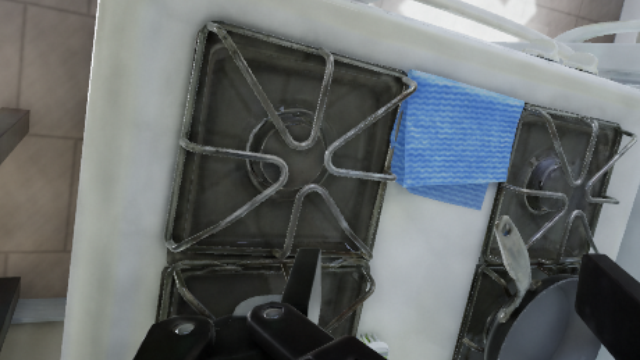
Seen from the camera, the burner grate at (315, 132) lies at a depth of 428 millimetres.
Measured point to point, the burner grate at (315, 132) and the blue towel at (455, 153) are 198 millimetres apart.
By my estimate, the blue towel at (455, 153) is 537 millimetres from the camera.
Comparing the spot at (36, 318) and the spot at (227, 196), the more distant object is the spot at (36, 318).
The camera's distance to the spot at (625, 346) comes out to 122 millimetres.
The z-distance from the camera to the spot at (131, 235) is 425 millimetres.
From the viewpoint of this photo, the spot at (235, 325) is 116 millimetres away.
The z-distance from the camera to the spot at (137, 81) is 388 millimetres.
